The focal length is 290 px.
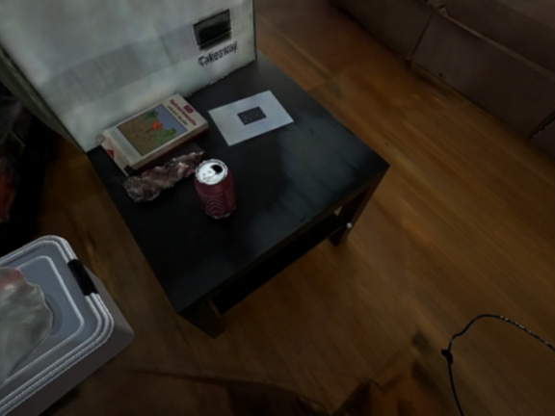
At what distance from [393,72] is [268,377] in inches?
60.84

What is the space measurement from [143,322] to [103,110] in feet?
2.107

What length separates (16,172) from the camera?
1070mm

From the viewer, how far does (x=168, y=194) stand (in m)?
0.627

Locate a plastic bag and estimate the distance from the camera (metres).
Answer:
(15, 324), 0.594 metres

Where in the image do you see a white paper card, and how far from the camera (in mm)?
[256, 111], 756 mm

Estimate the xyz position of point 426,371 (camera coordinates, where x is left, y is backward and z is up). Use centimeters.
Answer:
(-44.7, -88.8, -49.2)

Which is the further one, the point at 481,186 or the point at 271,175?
the point at 481,186

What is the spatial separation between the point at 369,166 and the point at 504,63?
1077 millimetres

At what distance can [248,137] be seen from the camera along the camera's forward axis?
712 millimetres

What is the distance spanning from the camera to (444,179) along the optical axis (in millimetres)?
1247

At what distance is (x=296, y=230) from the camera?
23.54 inches

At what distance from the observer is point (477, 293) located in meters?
1.012

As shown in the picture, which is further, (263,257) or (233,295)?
(233,295)

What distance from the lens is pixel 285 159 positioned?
0.686 metres

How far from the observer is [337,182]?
660mm

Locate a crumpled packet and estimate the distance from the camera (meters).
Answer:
(143, 192), 0.596 meters

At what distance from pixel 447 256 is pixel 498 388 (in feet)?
1.350

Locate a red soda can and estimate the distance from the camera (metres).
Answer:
(219, 184), 0.504 metres

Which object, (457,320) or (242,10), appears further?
(457,320)

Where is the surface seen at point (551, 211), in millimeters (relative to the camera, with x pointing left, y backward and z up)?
(-1100, -1187, -13)
